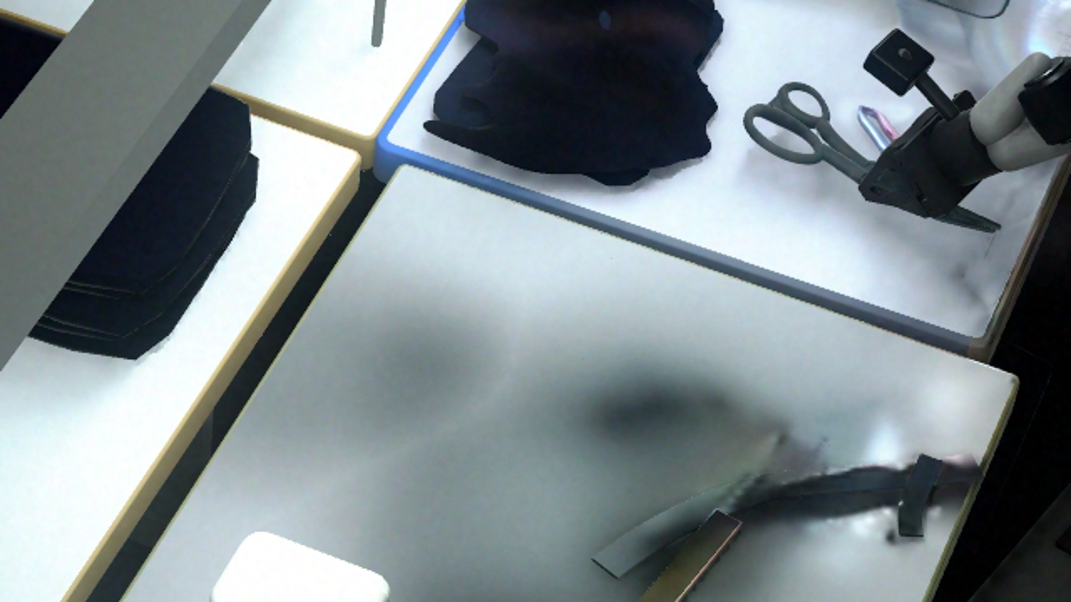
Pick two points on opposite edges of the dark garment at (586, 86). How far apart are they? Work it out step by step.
True size ≈ 21.3 cm
Opposite edges: (461, 86), (707, 86)
Size in pixels = 707 − 461 = 246 px
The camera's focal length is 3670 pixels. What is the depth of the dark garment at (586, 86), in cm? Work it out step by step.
Distance = focal length × true size / size in pixels = 3670 × 21.3 / 246 = 317.8 cm
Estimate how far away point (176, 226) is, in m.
2.799
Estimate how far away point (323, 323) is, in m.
2.889
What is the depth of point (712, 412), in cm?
286.4
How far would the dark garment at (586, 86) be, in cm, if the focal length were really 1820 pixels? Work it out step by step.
Distance = focal length × true size / size in pixels = 1820 × 21.3 / 246 = 157.6 cm
